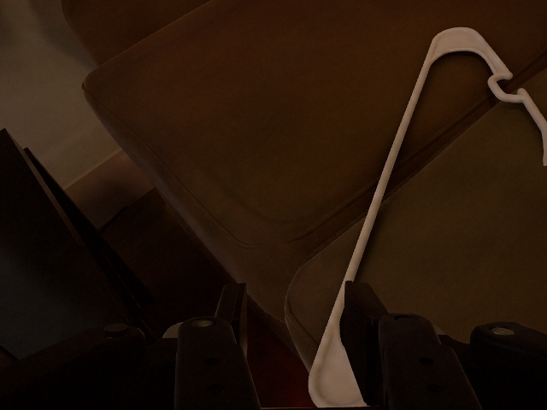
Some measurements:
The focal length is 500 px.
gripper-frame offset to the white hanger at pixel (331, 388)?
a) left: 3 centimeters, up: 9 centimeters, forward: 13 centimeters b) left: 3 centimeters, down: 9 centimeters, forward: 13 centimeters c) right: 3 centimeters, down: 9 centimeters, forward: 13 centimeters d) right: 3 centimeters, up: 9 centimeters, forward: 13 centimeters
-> c) right: 3 centimeters, down: 9 centimeters, forward: 13 centimeters
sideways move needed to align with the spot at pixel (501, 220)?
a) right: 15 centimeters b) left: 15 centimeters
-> a) right: 15 centimeters
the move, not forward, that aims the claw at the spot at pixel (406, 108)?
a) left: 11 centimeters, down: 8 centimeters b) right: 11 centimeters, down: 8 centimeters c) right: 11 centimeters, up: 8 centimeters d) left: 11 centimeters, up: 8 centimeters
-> c) right: 11 centimeters, up: 8 centimeters
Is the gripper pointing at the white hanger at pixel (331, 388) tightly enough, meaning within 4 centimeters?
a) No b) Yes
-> a) No
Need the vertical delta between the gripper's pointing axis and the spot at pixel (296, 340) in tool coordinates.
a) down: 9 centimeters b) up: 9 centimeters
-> a) down: 9 centimeters
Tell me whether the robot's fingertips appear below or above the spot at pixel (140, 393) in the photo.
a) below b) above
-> b) above
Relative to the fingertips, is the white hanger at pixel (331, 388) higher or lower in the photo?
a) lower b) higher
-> a) lower
